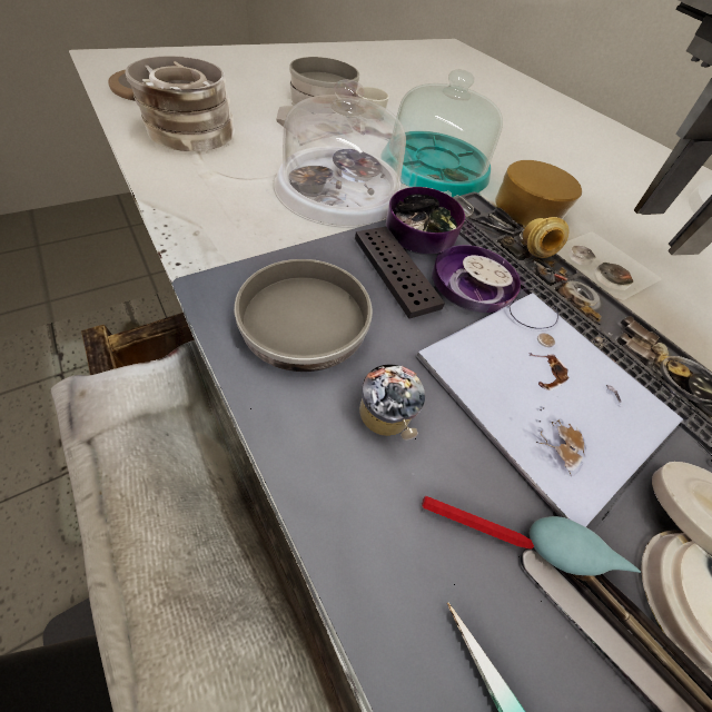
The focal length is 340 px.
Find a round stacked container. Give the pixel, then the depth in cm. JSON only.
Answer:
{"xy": [209, 120], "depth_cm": 25.7}

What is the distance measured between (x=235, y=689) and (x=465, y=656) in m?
0.092

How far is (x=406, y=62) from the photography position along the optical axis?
0.457 m

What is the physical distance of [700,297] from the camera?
0.782 ft

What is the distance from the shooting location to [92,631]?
2.585 feet

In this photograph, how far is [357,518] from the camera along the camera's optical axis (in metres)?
0.131

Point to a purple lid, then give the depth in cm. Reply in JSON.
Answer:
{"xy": [451, 265], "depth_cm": 22.1}

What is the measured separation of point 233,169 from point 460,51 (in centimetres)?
48.5

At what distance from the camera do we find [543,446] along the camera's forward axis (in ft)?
0.501

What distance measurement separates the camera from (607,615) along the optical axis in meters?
0.119

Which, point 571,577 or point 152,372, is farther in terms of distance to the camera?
point 152,372

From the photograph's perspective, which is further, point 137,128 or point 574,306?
point 137,128

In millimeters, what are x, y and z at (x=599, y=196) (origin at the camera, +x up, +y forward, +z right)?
(145, 306, 220)

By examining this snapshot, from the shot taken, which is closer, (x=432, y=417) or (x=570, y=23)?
(x=432, y=417)

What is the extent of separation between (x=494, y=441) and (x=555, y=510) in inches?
1.36

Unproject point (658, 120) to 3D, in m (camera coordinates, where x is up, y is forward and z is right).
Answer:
(0.363, 0.521, 0.466)

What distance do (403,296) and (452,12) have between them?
90.3 cm

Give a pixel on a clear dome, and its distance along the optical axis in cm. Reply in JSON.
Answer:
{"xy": [365, 150], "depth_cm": 20.8}

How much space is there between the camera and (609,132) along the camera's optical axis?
39.8cm

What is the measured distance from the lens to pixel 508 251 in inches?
9.46
